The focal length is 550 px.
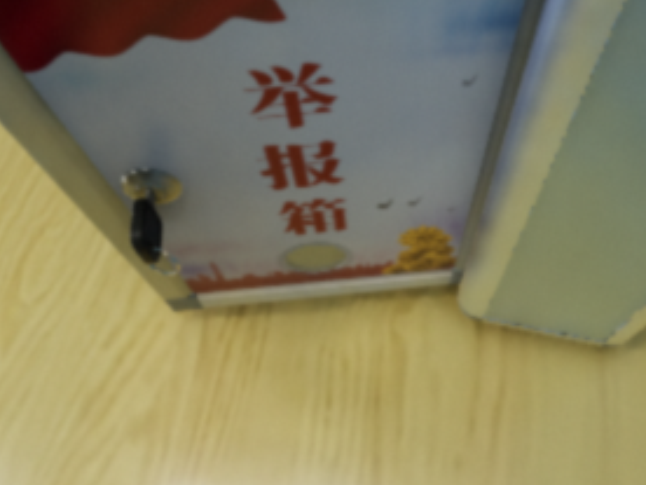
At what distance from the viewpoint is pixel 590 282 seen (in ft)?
0.800

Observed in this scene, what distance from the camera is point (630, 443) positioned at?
290mm

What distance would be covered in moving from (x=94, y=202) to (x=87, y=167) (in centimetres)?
2.3

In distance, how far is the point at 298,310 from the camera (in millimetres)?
346

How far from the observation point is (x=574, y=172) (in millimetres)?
181

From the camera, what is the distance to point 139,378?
1.110ft

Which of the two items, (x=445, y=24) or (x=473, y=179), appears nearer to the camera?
(x=445, y=24)

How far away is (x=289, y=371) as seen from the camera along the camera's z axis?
0.329 metres

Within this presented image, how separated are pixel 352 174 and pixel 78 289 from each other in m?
0.234

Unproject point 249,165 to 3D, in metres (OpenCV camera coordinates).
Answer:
(-0.028, -0.030, 0.213)

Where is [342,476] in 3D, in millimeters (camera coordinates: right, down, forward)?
(12, 126, 300)

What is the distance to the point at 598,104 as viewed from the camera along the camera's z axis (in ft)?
0.501

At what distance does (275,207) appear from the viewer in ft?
0.792

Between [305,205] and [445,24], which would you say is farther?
[305,205]

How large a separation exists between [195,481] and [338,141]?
0.694ft

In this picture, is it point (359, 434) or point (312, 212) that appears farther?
point (359, 434)

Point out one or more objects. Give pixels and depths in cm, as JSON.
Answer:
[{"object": "small key", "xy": [141, 221], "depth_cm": 20.2}]

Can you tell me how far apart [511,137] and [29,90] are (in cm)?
15.4
